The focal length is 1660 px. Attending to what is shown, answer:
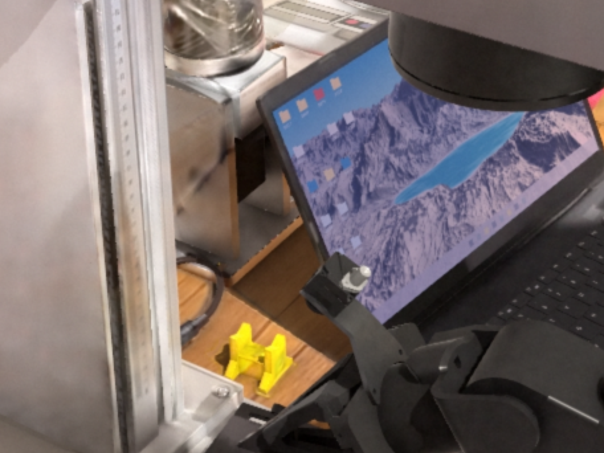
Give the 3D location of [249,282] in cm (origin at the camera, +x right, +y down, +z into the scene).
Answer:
(-4.0, 4.3, 127.1)

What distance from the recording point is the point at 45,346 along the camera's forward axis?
3.423 feet

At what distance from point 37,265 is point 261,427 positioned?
0.561 ft

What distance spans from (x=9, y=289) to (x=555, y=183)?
48.0 centimetres

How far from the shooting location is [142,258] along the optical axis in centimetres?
100.9

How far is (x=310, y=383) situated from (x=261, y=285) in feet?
0.395

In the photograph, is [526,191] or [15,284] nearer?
[15,284]

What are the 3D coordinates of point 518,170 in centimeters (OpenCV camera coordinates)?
(16.7, -4.3, 128.7)

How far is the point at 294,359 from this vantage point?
119.6 centimetres

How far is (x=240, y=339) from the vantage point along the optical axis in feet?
3.838

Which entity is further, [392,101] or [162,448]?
[392,101]

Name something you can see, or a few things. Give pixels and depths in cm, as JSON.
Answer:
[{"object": "black coiled cable", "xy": [194, 326], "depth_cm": 120.5}, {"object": "silver column", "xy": [40, 391], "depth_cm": 107.0}]

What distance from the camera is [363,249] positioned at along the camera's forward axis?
3.832ft

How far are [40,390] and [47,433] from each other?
3.7 centimetres

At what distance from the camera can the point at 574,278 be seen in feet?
4.057

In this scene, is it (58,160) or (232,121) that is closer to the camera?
(58,160)

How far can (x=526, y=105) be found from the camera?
0.604 meters

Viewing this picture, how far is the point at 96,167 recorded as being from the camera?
3.091 feet
